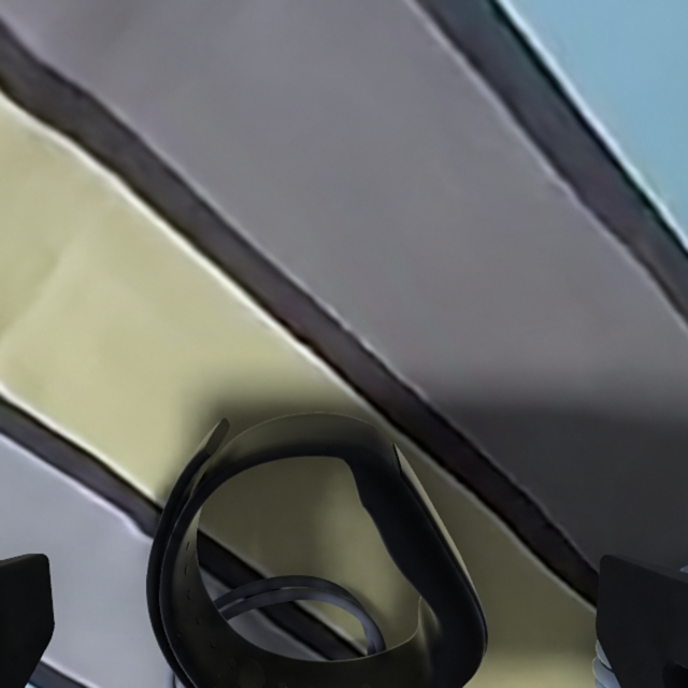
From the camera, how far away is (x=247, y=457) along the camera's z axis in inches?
2.79

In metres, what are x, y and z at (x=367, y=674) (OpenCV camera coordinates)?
(0.005, 0.068, 0.091)

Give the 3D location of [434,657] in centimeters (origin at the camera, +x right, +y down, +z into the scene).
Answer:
(1.6, 5.6, 7.9)

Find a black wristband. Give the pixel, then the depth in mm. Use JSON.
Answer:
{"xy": [442, 605], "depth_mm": 76}

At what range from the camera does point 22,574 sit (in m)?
0.064

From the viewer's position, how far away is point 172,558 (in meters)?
0.074

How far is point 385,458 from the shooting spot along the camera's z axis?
73 mm

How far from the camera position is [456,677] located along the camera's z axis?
7.9 centimetres

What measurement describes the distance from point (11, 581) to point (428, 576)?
6.2cm

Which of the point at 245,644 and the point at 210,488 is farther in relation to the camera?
the point at 245,644

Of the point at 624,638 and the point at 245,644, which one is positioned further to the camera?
the point at 245,644

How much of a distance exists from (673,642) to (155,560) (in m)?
0.075

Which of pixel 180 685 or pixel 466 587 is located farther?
pixel 180 685

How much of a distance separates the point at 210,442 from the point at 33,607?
3.5 centimetres

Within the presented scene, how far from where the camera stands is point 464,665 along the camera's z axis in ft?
0.256

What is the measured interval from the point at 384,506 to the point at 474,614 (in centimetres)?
2.6

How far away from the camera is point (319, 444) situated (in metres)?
0.071

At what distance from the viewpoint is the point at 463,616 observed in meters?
0.076
